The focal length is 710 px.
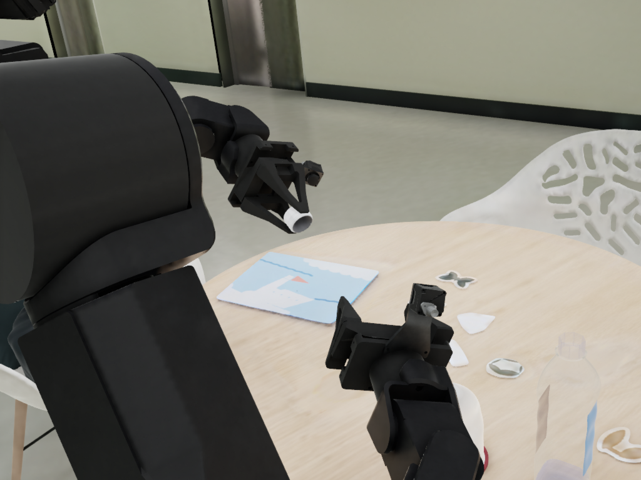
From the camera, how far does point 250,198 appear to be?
0.92 meters

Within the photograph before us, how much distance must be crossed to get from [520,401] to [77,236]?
30.88 inches

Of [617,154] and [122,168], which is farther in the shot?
[617,154]

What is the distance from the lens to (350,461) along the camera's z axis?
35.70 inches

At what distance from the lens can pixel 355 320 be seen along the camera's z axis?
2.294ft

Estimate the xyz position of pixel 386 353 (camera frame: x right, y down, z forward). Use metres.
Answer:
(0.064, 0.110, 0.687)

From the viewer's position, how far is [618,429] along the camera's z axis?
2.983ft

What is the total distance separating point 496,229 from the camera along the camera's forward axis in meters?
1.48

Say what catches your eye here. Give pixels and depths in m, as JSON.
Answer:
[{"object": "white chair", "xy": [22, 388], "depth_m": 1.469}, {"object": "white paper scrap", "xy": [474, 320], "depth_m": 1.170}, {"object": "brown sticker", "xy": [609, 444], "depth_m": 0.886}, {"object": "clear plastic bottle", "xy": [564, 377], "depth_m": 0.737}]

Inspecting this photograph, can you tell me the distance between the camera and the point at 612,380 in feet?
3.28

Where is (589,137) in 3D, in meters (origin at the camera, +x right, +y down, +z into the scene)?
(0.709, -0.270, 1.867)

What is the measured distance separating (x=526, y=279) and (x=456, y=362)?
292mm

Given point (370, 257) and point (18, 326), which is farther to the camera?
point (18, 326)

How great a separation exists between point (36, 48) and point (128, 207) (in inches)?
5.88

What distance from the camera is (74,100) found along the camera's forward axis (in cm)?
34.2

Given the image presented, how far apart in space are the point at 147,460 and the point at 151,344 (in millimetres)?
54

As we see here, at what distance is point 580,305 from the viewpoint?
1184 mm
